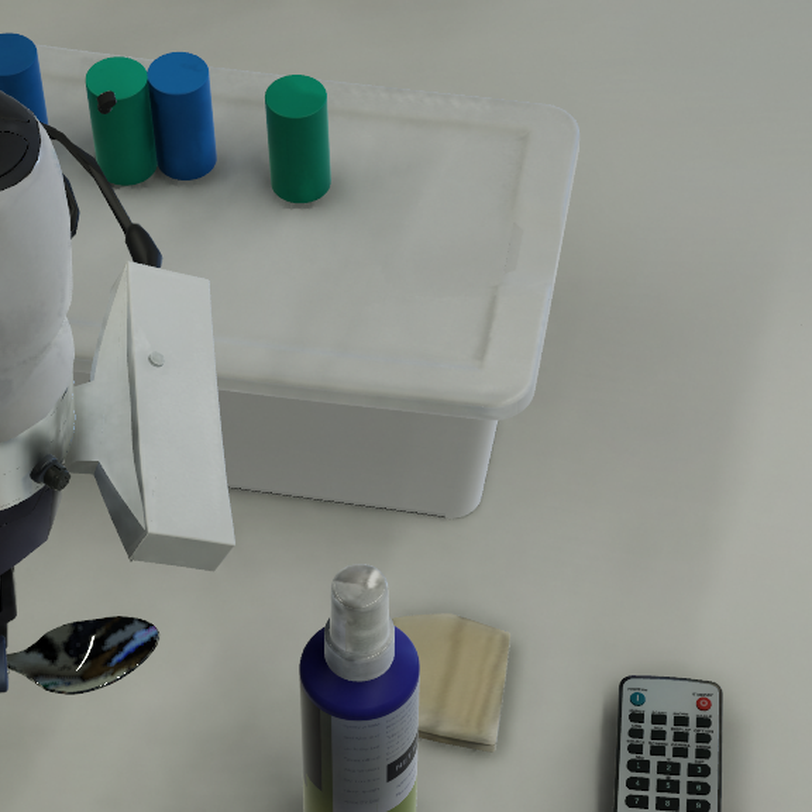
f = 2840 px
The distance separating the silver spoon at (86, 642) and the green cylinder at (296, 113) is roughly 0.3 meters.
